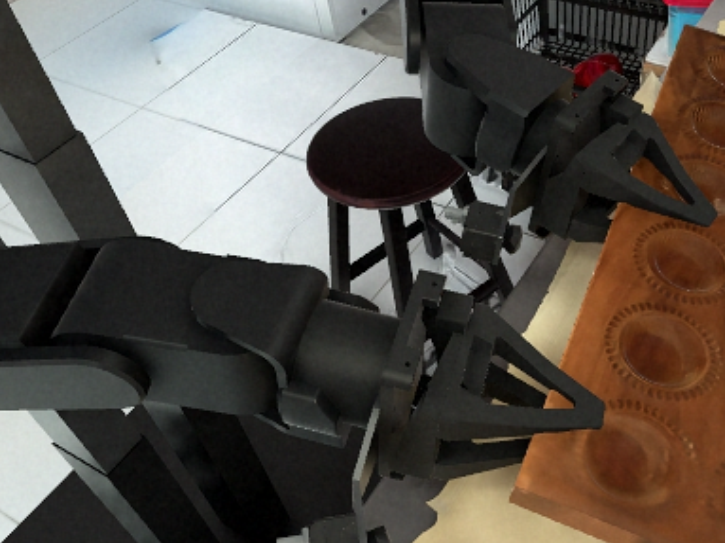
Prompt: Would the stool near (368, 139) be more than 200cm from the camera in this shot?
Response: No.

Prompt: In this picture, how far from the camera is point (281, 288)?
Response: 37.8cm.

Prompt: distance from camera to point (678, 326)?
Response: 39.1cm.

Prompt: Quick one: point (555, 339) nearer the lens than point (320, 492)?
Response: Yes.

Prompt: Estimate the true distance between the stool near (368, 139) and point (555, 339).
Response: 87.6cm.

Prompt: How far from the camera would you say point (212, 513) is?
Response: 113.2cm.

